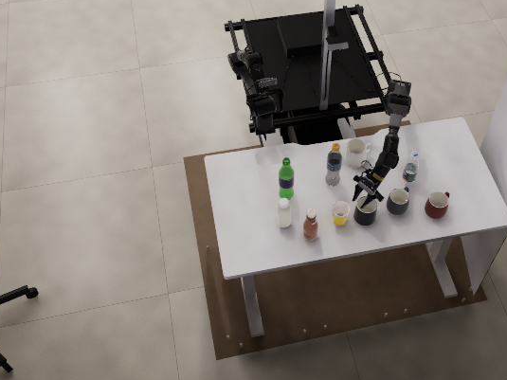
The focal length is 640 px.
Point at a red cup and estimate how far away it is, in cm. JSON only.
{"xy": [433, 207], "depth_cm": 253.7}
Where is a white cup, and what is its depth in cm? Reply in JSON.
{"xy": [359, 154], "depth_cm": 267.3}
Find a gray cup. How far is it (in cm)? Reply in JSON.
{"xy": [398, 197], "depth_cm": 262.0}
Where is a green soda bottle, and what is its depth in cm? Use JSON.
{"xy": [289, 192], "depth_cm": 257.3}
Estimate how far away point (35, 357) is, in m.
2.908
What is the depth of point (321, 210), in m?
2.600
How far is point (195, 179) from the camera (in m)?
3.522
